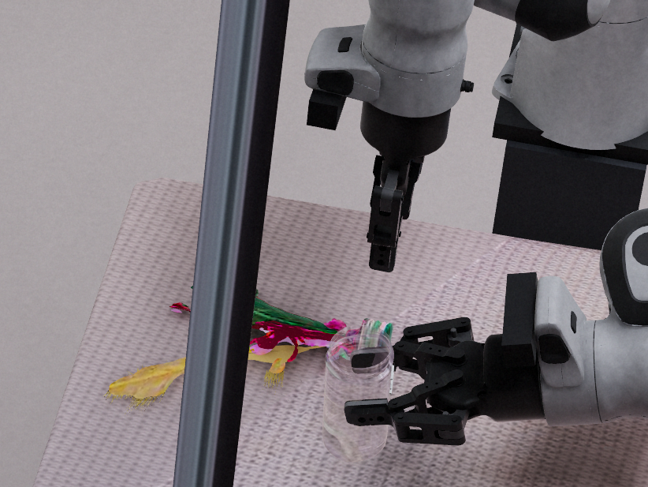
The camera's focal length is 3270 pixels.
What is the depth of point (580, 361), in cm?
273.7
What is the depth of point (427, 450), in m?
2.876
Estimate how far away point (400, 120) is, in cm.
273.9
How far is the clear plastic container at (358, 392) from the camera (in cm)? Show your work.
Physical span ≈ 12.2 cm
Edges: (355, 461), (361, 325)
Span in the image = sqrt((361 - 355)^2 + (461 - 325)^2) = 136 px
Distance = focal length * physical span / span in the image = 3270 * 12.2 / 136 = 293.3 cm
